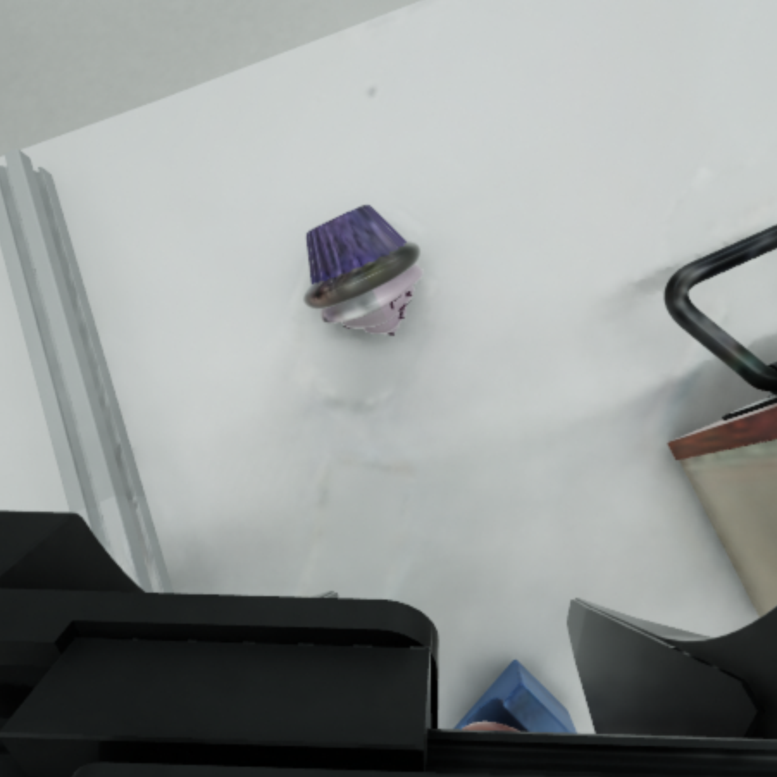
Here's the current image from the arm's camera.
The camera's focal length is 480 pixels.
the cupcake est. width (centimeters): 4.7
